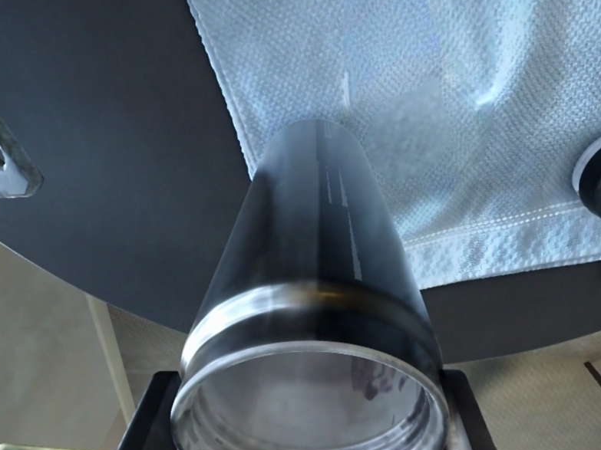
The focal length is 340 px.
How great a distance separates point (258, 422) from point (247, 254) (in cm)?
6.8

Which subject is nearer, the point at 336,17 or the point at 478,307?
the point at 336,17

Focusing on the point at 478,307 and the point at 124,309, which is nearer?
the point at 478,307

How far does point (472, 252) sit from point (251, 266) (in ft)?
1.001

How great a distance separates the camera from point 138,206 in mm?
341

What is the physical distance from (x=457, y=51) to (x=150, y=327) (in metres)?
1.557

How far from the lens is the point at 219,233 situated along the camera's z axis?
35.1 cm

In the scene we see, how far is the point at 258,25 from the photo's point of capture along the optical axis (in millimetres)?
255

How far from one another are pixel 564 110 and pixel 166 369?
1.767m

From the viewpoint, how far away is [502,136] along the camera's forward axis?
280mm

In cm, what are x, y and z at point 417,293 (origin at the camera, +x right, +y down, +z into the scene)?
(3.7, 2.2, 10.6)

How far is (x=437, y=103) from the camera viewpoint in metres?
0.274

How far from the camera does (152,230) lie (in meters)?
0.353

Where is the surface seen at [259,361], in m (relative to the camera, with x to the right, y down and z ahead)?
(-0.018, 0.060, 0.149)

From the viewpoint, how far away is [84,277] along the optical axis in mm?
388

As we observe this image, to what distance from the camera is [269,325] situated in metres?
0.079

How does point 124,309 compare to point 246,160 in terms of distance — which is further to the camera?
point 124,309
